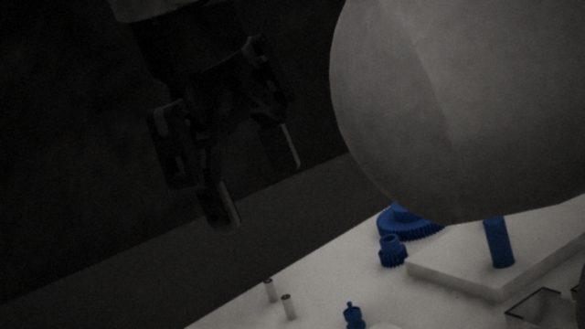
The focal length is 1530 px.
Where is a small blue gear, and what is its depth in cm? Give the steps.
Position in the image: (388, 256)
Edge pixels: (387, 235), (396, 265)
Apparent span = sqrt((396 - 387)**2 + (265 - 235)**2) = 31 px
True span ~ 2.6 cm
Distance from the camera = focal length * true span / apparent span = 1530 * 2.6 / 31 = 128.3 cm
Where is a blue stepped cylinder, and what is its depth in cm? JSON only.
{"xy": [354, 312], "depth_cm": 112.1}
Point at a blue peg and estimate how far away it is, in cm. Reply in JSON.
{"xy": [495, 232], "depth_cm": 110.9}
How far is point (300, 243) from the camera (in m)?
1.305
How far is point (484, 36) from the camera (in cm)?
51.7
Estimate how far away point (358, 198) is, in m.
1.357
